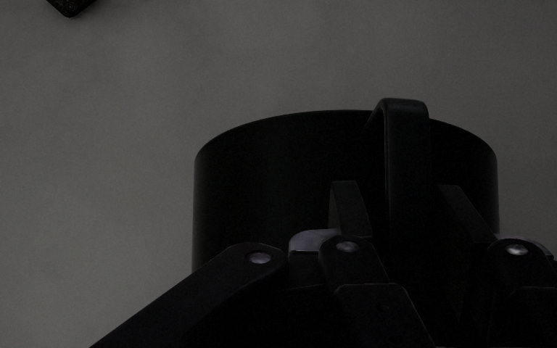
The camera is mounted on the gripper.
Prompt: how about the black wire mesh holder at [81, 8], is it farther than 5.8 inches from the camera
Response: Yes.

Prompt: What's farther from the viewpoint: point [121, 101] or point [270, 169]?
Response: Point [121, 101].

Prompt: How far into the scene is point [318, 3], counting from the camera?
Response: 14.8 inches.

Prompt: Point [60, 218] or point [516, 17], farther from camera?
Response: Point [516, 17].

